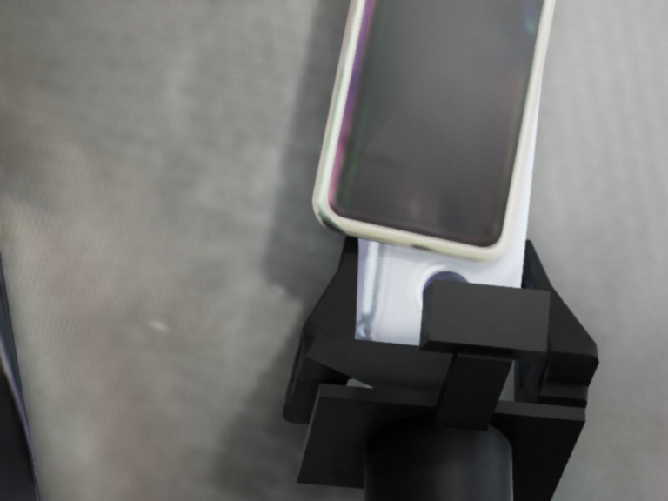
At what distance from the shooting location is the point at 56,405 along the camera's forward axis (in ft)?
3.19

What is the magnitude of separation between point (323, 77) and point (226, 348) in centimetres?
12.2

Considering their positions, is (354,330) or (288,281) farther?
(288,281)

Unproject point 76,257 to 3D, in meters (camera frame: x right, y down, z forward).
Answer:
(-0.106, 0.003, 0.981)

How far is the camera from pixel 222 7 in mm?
1006

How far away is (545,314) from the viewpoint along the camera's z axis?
0.85m

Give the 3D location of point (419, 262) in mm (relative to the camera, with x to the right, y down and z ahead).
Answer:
(34, 5, 961)

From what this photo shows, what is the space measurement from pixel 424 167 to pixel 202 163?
0.10m

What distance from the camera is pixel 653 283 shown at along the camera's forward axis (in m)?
1.01

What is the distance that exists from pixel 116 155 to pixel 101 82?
3.2 centimetres

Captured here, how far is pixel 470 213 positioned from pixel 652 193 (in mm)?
102

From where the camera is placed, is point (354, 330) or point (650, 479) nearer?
point (354, 330)

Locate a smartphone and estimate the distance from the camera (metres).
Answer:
[442,161], 0.958 metres

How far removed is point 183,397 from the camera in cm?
97.8

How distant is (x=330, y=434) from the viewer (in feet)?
3.01

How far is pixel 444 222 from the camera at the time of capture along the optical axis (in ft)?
3.13

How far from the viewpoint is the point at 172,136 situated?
994 mm
